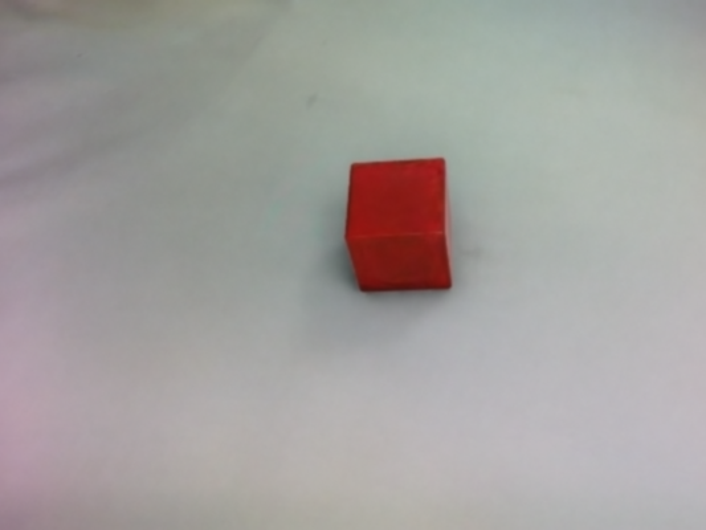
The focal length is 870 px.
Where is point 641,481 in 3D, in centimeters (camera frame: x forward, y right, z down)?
(38.4, 12.9, 9.6)

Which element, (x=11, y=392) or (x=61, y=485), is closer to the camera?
(x=61, y=485)

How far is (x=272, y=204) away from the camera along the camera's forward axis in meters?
0.512

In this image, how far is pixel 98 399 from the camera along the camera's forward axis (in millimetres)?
455

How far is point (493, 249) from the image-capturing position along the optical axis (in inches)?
18.42

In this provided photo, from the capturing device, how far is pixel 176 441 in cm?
43.3

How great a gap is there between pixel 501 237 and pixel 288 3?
0.831 feet

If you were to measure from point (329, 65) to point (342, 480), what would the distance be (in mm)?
285

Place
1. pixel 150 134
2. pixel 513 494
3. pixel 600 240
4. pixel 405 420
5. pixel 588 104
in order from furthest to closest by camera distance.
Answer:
pixel 150 134 > pixel 588 104 > pixel 600 240 > pixel 405 420 > pixel 513 494

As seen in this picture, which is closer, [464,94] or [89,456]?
[89,456]

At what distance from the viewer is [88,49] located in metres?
0.622

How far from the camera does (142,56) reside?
608 millimetres

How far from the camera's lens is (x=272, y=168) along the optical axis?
52.8 cm

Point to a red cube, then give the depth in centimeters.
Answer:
[402,236], 42.0 centimeters

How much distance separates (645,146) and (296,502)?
0.277 meters

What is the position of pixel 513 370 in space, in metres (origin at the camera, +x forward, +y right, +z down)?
(0.425, 0.079, 0.052)

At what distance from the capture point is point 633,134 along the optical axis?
49.8 cm

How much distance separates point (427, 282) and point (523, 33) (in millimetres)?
205
